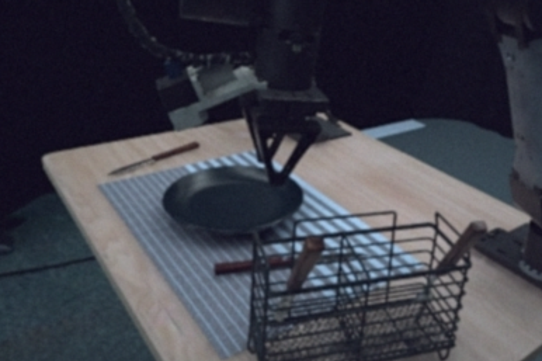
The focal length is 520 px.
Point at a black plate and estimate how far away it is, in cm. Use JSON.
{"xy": [204, 191], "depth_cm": 83.8}
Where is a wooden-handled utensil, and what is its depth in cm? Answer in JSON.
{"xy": [464, 245], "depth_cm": 47.1}
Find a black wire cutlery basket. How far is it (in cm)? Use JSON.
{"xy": [260, 354], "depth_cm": 49.1}
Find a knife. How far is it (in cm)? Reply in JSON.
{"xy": [240, 267], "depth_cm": 66.3}
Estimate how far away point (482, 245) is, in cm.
74.8
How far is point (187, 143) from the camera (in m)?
1.043
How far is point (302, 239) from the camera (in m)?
0.529
